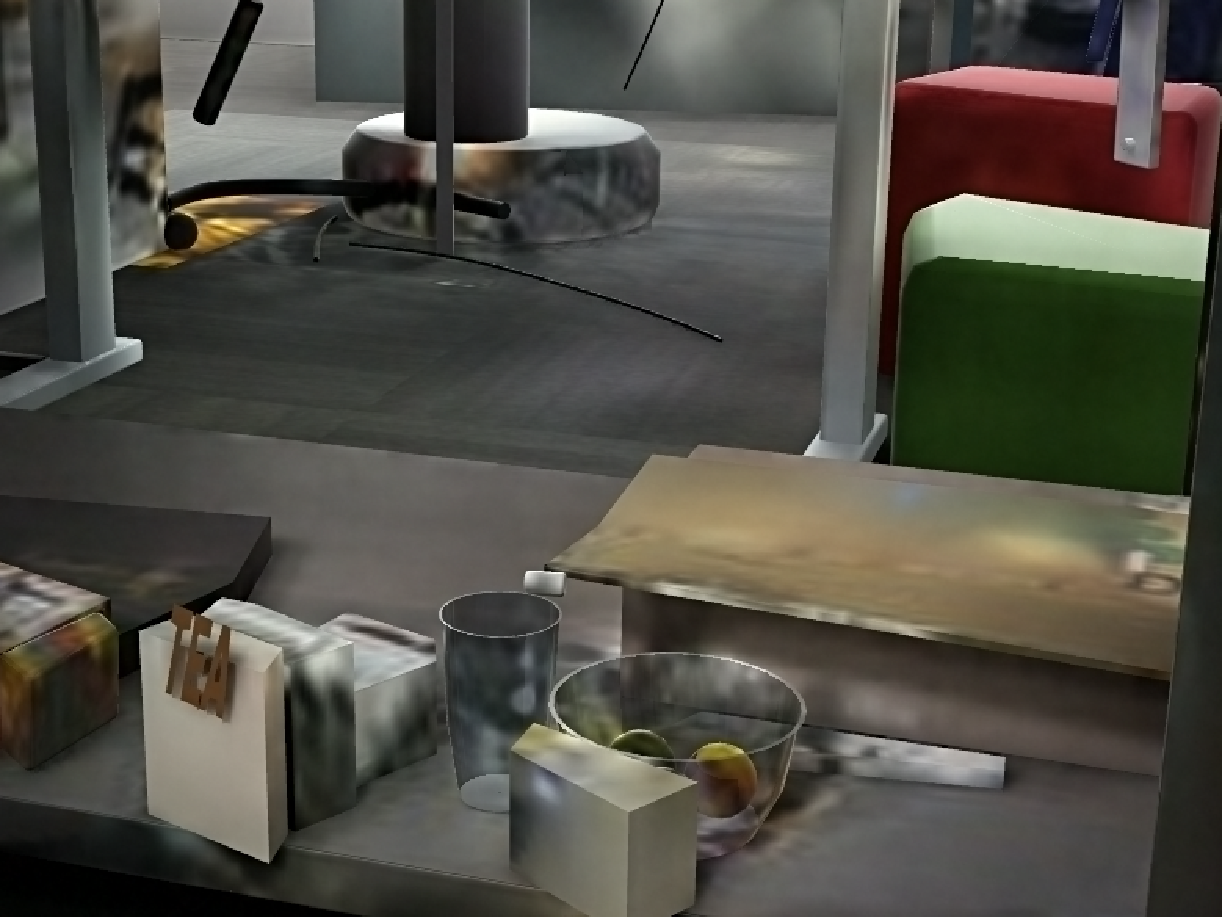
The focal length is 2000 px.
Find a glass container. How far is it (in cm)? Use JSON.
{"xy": [484, 660], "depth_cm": 108.7}
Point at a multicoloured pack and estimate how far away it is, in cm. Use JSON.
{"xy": [58, 695], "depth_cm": 116.9}
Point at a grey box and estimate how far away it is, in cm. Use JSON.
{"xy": [301, 729], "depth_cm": 108.7}
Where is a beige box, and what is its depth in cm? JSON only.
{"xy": [578, 836], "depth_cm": 101.3}
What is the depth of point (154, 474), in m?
1.691
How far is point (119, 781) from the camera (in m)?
1.153
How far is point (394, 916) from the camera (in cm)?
107.7
